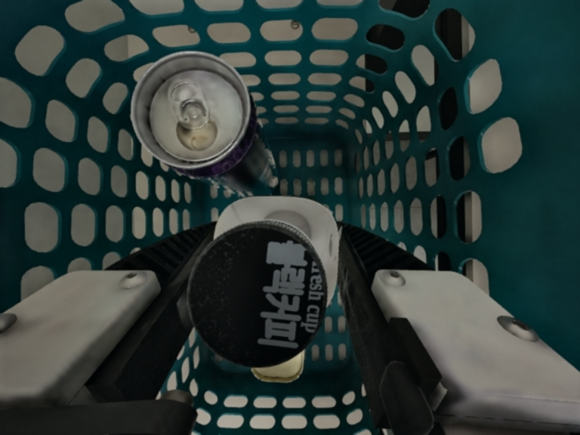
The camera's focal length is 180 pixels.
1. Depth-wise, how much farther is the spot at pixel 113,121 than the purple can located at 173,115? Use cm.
approximately 4.9 centimeters
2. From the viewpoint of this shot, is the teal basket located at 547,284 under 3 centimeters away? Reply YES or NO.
NO
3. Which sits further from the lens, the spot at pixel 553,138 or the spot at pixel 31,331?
the spot at pixel 553,138
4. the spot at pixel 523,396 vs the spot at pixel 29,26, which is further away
the spot at pixel 29,26
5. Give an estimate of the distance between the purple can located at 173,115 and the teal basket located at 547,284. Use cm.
approximately 17.0 centimeters
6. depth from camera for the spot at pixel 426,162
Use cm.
approximately 94.5 centimeters
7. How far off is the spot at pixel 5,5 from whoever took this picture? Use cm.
approximately 8.2 centimeters
